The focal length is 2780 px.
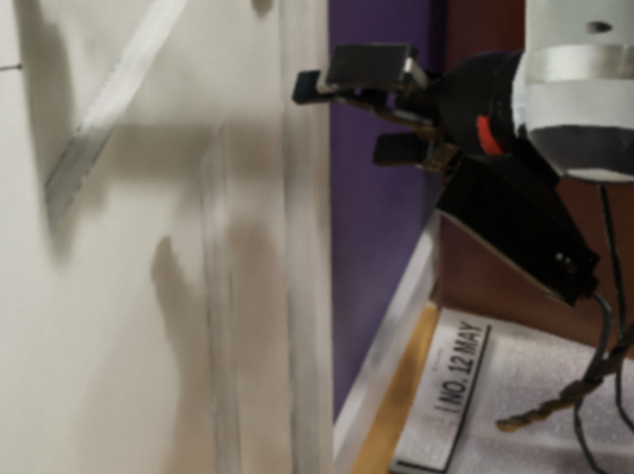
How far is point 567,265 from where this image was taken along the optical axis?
1740 millimetres

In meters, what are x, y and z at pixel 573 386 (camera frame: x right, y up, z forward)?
(0.148, -0.086, 1.610)

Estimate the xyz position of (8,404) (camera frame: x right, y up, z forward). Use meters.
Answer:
(-0.199, -0.108, 1.793)

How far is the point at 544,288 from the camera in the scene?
1752mm

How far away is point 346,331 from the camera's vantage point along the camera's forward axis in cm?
268.7

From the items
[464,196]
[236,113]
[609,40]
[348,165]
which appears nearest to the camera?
[609,40]

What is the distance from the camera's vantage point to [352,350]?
8.962ft

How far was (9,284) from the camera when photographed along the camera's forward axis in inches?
68.33

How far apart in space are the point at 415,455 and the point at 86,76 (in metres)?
1.05

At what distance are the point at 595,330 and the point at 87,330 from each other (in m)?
1.05

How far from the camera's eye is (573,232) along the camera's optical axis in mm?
1743

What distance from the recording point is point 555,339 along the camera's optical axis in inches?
113.74

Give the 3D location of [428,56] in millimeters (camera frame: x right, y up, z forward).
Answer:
(108, 175, 2706)

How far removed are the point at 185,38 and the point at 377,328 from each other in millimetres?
913

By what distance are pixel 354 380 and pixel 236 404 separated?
427 millimetres

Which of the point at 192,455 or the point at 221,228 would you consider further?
the point at 192,455

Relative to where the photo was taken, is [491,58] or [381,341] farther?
[381,341]

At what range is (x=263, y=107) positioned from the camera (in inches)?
86.22

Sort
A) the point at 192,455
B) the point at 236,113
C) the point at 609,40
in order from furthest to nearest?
the point at 192,455
the point at 236,113
the point at 609,40

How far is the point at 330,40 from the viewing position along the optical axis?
2330mm

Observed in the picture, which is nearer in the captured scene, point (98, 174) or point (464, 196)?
point (464, 196)

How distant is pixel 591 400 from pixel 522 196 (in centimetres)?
116.6

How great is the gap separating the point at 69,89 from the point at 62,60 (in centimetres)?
3.3
